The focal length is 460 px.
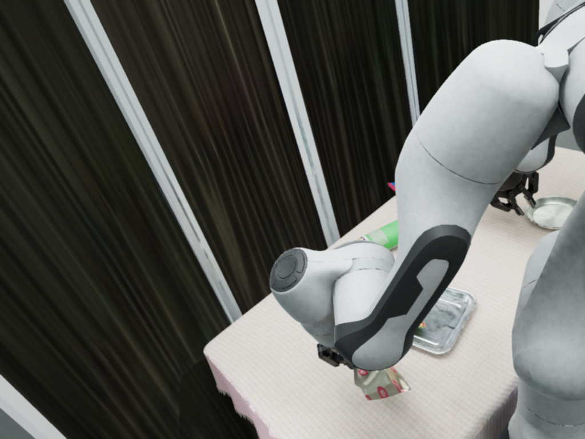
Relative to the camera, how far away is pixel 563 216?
121.6 cm

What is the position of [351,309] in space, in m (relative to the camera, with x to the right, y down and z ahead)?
(0.076, 0.116, 0.598)

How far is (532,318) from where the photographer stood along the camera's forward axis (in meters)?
0.55

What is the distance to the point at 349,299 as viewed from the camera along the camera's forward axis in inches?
23.94

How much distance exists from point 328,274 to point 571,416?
0.41m

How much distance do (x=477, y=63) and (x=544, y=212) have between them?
0.99 m

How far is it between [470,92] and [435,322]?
75.2 centimetres

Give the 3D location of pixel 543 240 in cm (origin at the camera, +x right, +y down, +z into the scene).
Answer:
(36.1, 3.1, 66.8)

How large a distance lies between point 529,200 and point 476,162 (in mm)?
849

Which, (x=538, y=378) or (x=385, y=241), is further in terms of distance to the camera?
(x=385, y=241)

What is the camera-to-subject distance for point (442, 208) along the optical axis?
471 mm

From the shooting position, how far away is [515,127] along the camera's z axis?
0.41 meters

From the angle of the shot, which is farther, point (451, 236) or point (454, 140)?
point (451, 236)

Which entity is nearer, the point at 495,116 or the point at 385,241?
the point at 495,116

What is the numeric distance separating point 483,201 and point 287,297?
0.29 m

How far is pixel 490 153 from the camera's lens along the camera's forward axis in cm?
42.7

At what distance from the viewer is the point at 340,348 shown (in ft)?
1.96

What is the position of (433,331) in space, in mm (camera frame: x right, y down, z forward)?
(317, 251, 1042)

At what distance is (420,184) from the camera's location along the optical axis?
0.47 metres

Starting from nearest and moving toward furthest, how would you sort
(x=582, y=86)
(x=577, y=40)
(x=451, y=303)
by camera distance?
(x=582, y=86)
(x=577, y=40)
(x=451, y=303)

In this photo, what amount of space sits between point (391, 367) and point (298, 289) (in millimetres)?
329

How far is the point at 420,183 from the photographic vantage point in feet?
1.56

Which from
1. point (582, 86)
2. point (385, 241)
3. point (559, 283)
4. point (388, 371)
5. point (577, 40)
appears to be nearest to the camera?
point (582, 86)
